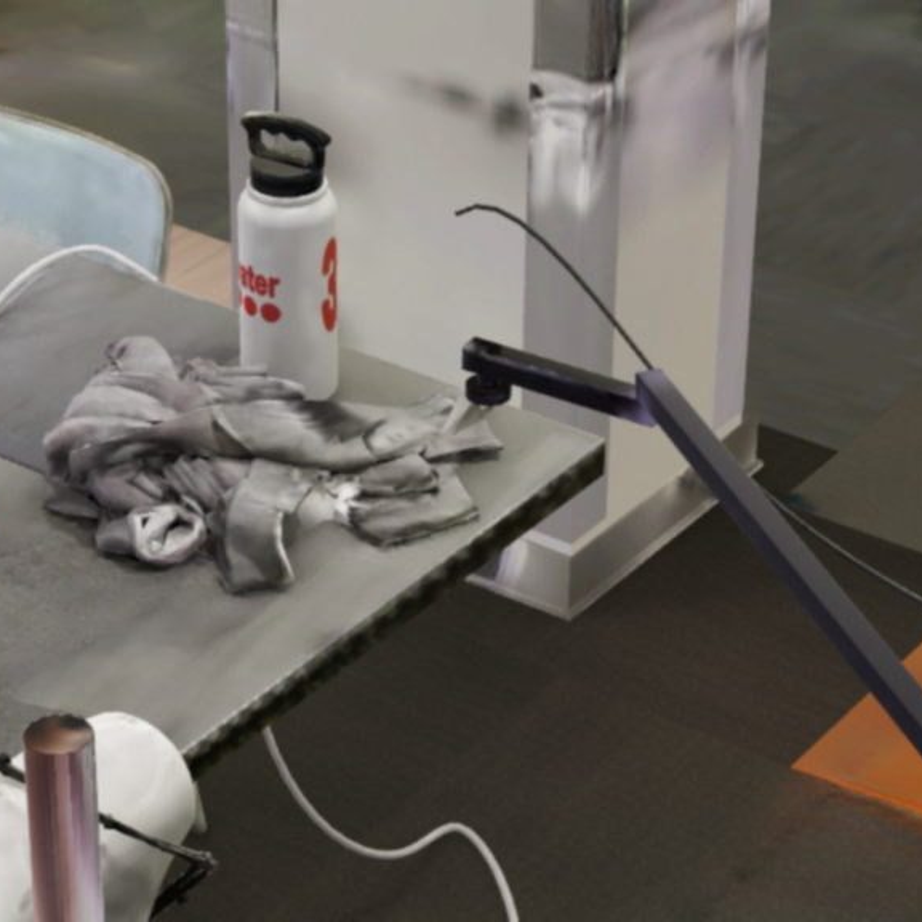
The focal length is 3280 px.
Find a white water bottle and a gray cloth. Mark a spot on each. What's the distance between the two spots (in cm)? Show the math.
White water bottle: pixel (268, 237), depth ≈ 297.5 cm
Gray cloth: pixel (213, 431), depth ≈ 285.5 cm
Gap in the image plane ≈ 18.2 cm
Depth gap = 297.5 − 285.5 = 12.0 cm
Straight-line distance = √(gap in the image plane² + depth gap²) = √(18.2² + 12.0²) = 21.8 cm
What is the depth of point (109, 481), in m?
2.852
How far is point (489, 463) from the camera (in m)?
2.986
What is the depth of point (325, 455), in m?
2.877
